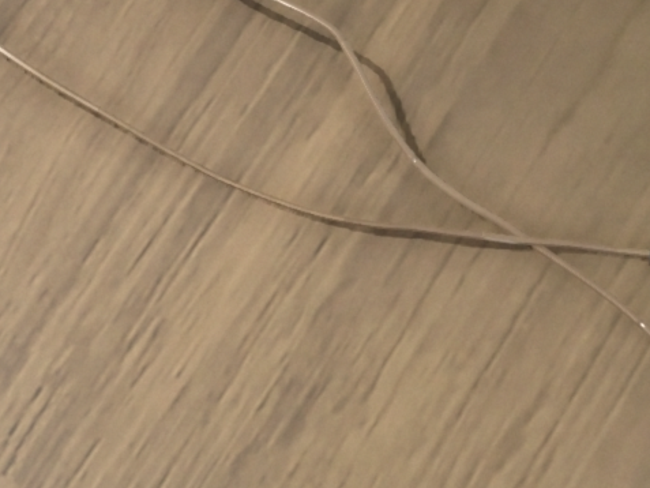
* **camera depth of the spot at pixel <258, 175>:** 26 inches.
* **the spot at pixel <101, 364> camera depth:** 25 inches.
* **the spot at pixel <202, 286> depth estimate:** 25 inches.
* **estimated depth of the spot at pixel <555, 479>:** 24 inches.
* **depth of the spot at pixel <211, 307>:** 25 inches.
